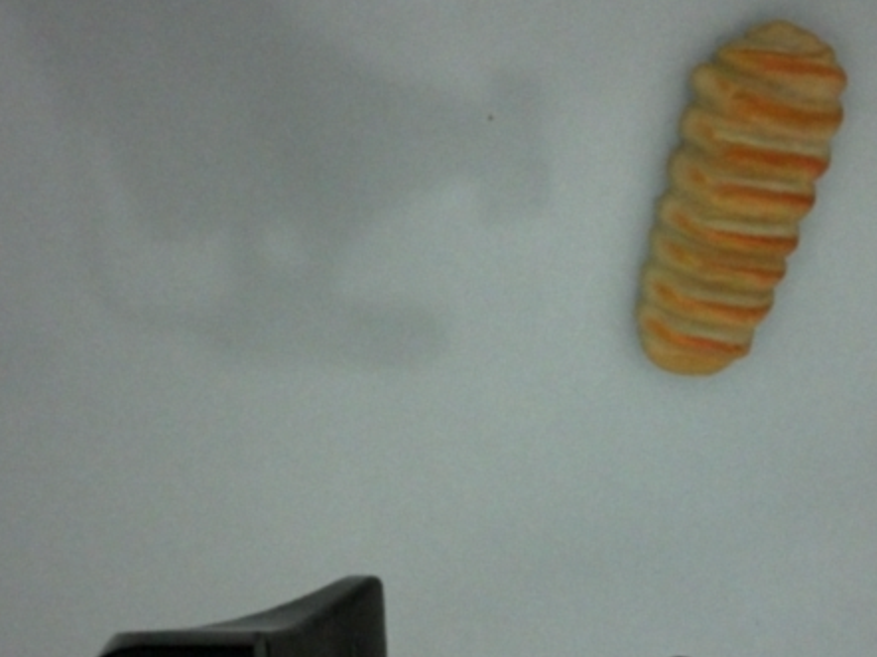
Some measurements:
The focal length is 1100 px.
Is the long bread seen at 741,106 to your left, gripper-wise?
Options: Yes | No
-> No
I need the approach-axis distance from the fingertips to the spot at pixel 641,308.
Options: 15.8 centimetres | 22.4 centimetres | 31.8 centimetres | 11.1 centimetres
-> 31.8 centimetres
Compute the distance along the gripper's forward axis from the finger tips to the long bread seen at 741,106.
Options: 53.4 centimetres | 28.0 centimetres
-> 28.0 centimetres
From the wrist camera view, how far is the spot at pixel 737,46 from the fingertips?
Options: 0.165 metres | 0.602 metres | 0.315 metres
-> 0.315 metres
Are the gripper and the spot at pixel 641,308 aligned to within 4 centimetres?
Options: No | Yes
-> Yes
